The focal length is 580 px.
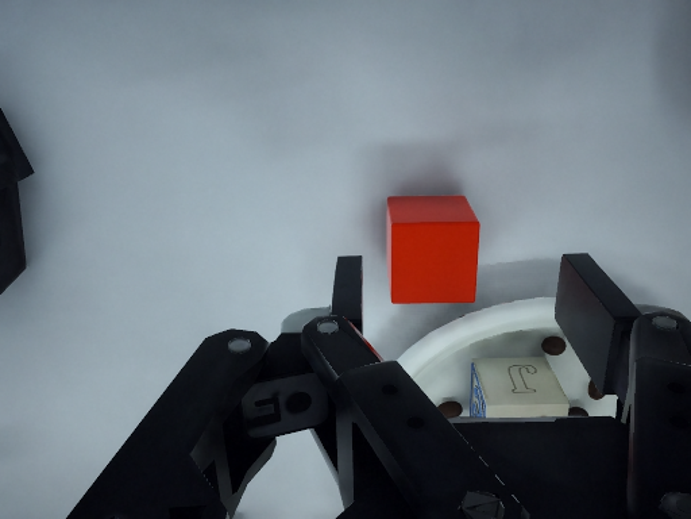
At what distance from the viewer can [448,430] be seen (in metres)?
0.087

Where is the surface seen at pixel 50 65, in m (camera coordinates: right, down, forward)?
(-0.102, -0.067, 0.200)

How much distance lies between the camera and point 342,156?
8.28 inches

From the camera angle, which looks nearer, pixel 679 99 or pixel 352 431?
pixel 352 431

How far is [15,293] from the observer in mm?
237

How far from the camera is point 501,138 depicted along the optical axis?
0.206 m

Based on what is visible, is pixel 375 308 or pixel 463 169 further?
pixel 375 308

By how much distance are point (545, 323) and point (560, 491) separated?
0.144 meters

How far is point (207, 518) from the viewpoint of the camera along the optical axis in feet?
0.260

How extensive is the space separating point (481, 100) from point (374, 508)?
0.155 m

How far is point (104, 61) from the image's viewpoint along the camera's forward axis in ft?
0.654

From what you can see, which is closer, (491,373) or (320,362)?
(320,362)

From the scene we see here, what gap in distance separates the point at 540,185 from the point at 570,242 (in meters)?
0.026

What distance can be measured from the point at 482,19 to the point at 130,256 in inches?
6.12

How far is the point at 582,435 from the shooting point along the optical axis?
9.6cm

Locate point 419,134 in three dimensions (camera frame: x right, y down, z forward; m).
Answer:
(0.026, -0.044, 0.207)

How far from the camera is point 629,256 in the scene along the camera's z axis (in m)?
0.223
